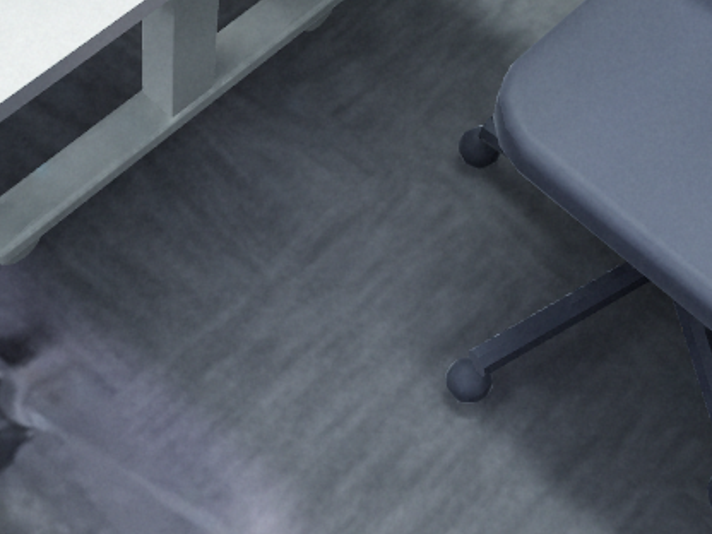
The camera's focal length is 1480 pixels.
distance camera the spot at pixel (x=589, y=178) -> 5.2 ft.
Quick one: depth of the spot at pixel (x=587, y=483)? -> 6.3 ft.
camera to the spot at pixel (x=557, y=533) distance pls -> 6.2 ft.
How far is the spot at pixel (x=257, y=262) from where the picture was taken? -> 6.6 ft.
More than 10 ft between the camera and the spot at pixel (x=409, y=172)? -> No.
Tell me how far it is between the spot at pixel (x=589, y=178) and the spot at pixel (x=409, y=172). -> 1.8 ft.
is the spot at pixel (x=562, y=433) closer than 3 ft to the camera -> No.
